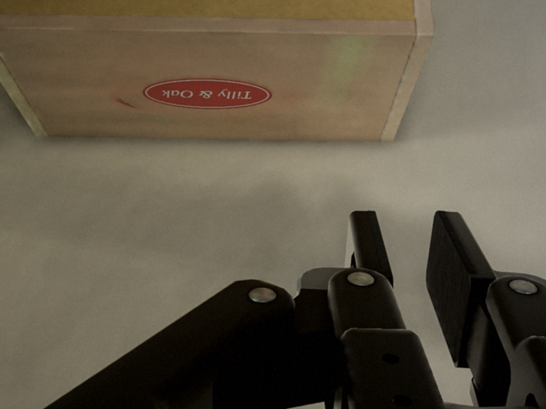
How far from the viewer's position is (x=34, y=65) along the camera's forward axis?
0.635ft

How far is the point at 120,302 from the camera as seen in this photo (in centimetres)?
21.2

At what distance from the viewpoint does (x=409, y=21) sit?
0.591 feet

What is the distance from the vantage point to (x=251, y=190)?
0.750 ft

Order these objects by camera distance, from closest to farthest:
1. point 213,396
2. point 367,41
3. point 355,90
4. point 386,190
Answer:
point 213,396 < point 367,41 < point 355,90 < point 386,190

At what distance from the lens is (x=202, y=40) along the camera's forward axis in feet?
0.596

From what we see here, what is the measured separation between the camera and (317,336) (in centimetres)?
11.7

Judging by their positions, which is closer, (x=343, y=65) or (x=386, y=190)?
(x=343, y=65)

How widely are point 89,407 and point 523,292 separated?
0.078m

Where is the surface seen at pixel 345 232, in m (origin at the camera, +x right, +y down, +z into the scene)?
(0.025, 0.010, 0.223)

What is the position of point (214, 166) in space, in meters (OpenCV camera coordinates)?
(-0.021, -0.013, 0.232)

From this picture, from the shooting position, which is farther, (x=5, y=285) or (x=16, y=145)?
(x=16, y=145)

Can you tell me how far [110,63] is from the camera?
0.631ft

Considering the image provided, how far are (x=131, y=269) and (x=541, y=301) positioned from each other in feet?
0.452

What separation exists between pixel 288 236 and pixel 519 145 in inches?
3.60

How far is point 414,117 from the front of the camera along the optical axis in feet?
0.791

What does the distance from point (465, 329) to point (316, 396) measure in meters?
0.035

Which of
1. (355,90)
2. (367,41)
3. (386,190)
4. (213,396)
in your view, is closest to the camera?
(213,396)

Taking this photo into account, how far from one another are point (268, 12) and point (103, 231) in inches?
3.68

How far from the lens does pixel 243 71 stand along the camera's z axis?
195mm

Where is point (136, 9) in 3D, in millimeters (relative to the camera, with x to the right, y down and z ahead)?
(-38, -54, 181)

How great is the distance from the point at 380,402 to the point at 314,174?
0.497 feet

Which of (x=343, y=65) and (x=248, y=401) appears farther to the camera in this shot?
(x=343, y=65)
